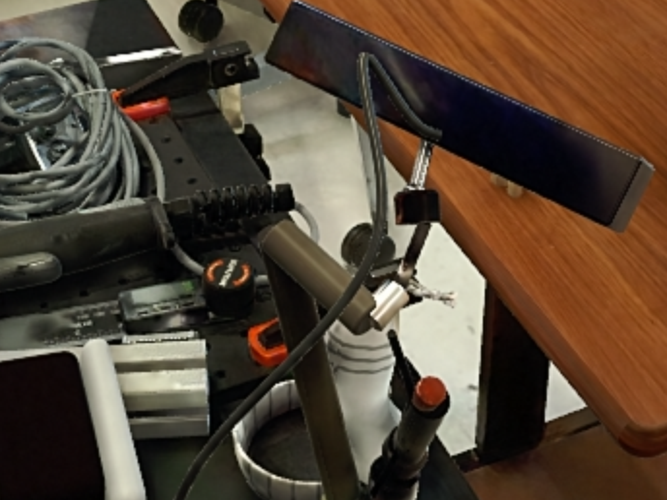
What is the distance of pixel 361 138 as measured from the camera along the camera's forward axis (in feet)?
6.911

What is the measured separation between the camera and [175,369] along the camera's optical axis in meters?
0.880

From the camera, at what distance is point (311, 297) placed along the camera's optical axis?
0.692m

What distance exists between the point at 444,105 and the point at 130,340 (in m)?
0.310

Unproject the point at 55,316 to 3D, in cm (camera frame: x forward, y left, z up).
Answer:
(94.8, 16.8, -4.0)

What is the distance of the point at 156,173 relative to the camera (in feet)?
3.464

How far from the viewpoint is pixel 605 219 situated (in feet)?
2.019

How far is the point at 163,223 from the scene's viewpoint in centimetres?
95.8

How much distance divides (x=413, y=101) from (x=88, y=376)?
0.271 metres

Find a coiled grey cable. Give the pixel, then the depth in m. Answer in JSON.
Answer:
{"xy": [117, 146], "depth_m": 1.036}

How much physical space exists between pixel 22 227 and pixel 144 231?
7.4 centimetres

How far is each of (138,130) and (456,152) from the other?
1.532 feet

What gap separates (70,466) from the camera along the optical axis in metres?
0.773

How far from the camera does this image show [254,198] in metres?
0.995

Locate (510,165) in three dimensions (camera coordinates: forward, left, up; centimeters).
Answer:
(63.1, -7.2, 3.4)
